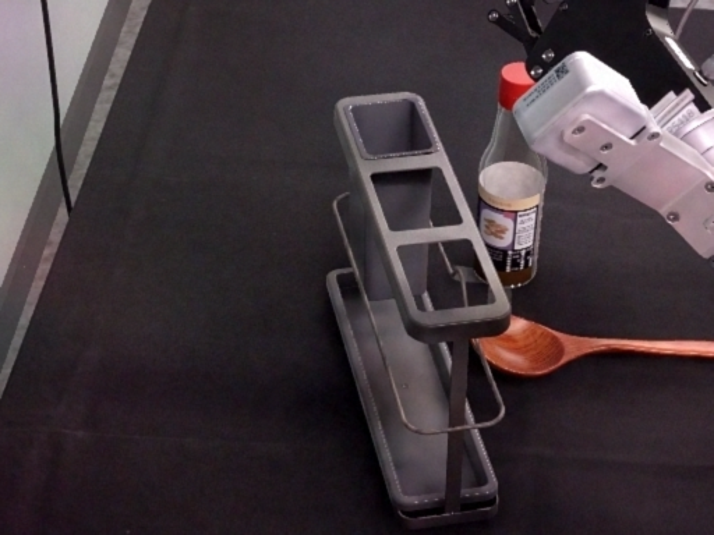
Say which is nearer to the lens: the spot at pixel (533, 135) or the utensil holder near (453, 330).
spot at pixel (533, 135)
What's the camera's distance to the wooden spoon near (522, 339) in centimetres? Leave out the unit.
116.0
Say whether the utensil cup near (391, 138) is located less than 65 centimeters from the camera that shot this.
No
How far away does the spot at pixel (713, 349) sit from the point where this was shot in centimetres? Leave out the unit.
114.5
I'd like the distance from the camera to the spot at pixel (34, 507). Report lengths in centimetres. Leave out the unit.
103.8
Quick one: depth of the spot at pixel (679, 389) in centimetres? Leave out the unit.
113.1
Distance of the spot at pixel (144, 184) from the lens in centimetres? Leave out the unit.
130.3
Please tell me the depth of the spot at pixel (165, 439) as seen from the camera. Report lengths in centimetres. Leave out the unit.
108.5
